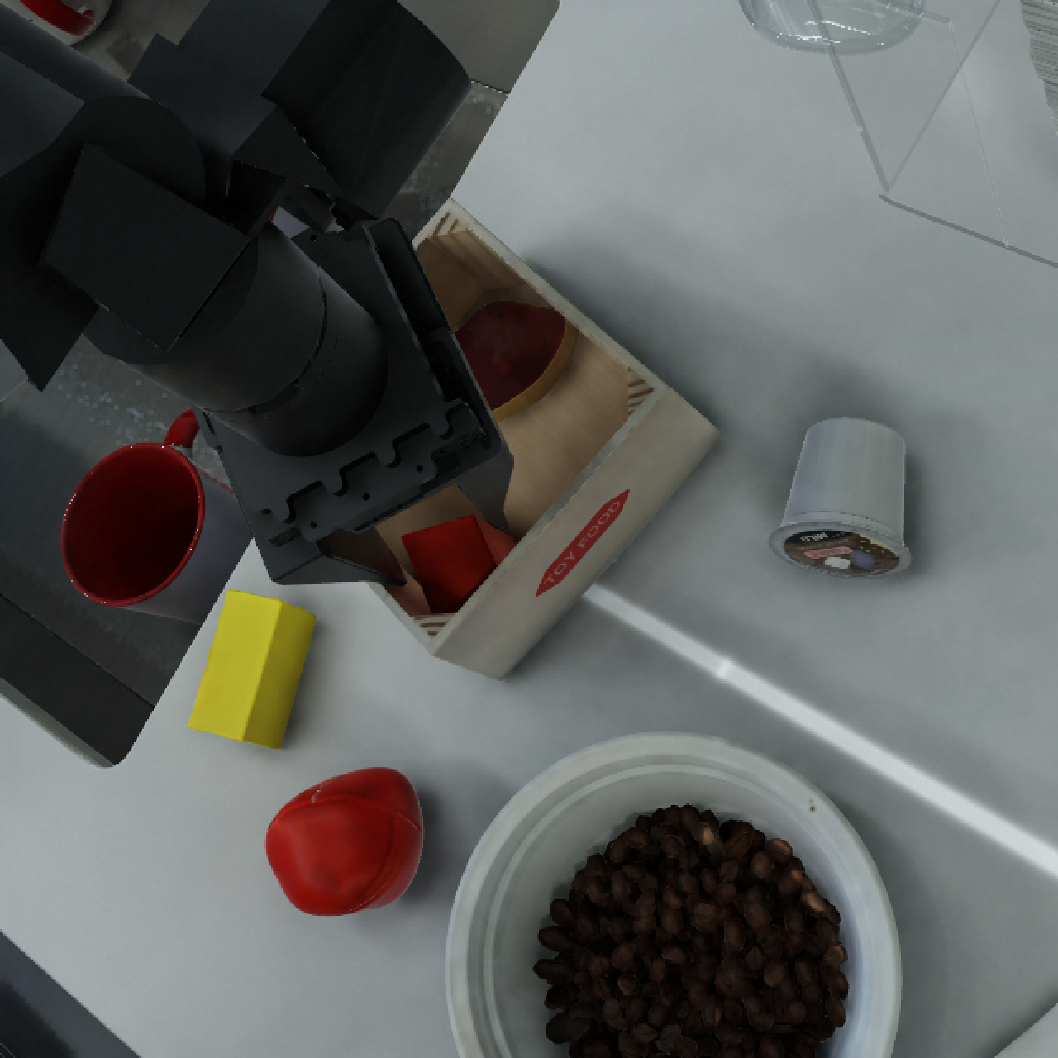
**Question:** Now find how far the small white container @ column 824, row 516 is from the red rounded toy @ column 371, row 834. In inches, please.
**Answer:** 8.0 inches

**Question:** How wide is the red rounded toy @ column 371, row 834, so I know how far to open the claw in inches?
**Answer:** 2.4 inches

**Question:** Is the small white container @ column 824, row 516's width bigger than 3.1 inches? Return a boolean.
**Answer:** false

**Question:** The small white container @ column 824, row 516 — how long is it in inches?
**Answer:** 2.3 inches

